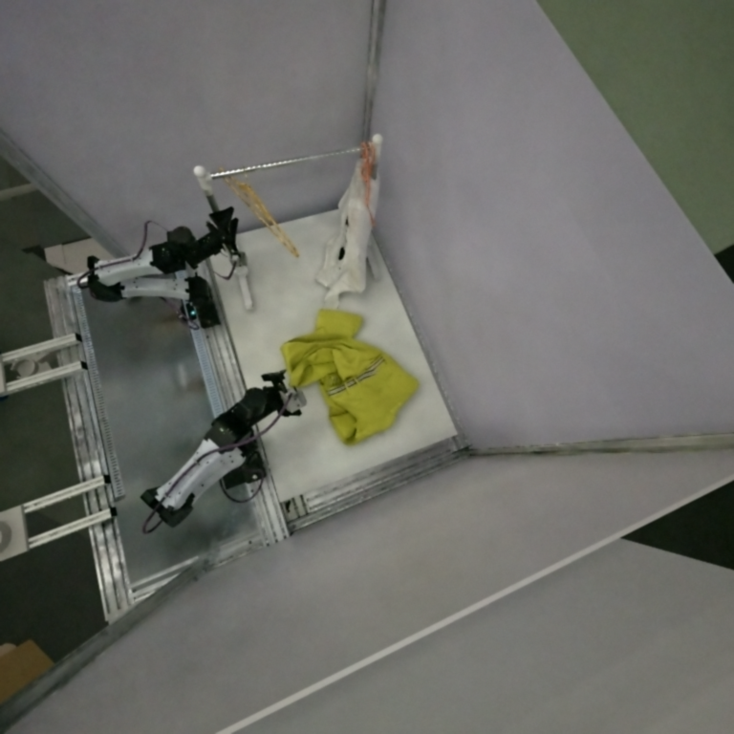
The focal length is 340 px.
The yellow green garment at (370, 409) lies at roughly 122 cm from the camera.
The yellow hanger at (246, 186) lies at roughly 105 cm from the camera.
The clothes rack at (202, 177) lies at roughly 94 cm from the camera.
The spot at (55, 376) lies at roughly 121 cm from the camera.
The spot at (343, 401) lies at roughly 122 cm from the camera.
